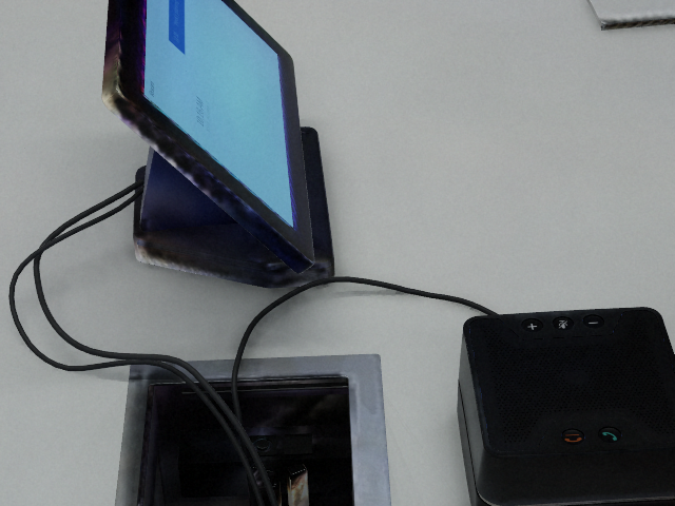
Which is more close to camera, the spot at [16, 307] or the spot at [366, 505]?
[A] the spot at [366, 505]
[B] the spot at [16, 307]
[A]
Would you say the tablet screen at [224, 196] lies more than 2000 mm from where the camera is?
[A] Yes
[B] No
[B]
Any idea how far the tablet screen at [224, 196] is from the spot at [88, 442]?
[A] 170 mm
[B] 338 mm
[A]
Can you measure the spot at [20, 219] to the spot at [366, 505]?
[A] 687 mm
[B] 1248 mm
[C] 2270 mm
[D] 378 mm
[D]
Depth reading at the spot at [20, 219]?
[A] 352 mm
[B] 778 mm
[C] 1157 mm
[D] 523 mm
[C]
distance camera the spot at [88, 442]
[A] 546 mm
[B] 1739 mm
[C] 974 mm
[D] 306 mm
[C]
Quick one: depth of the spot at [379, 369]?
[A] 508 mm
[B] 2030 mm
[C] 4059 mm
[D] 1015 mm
[D]
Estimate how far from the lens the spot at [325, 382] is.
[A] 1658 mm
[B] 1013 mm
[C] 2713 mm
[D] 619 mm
[B]
